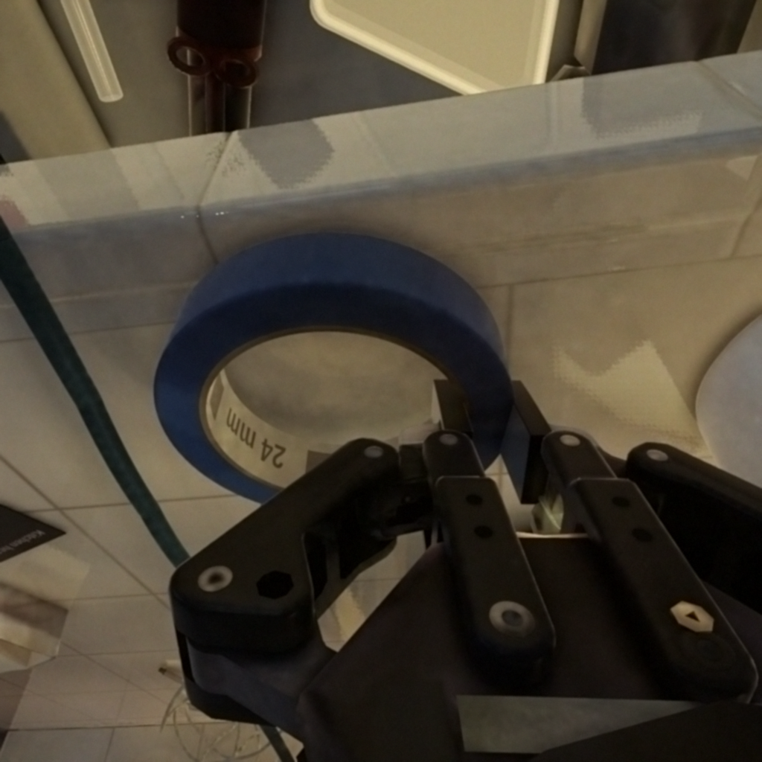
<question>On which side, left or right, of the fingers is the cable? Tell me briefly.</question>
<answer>That's left.</answer>
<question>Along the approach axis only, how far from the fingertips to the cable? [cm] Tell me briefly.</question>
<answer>Approximately 17.5 cm.</answer>
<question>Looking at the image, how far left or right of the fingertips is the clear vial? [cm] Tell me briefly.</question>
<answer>From here, 17.2 cm left.</answer>
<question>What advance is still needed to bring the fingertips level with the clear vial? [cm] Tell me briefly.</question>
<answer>Estimated 16.4 cm.</answer>
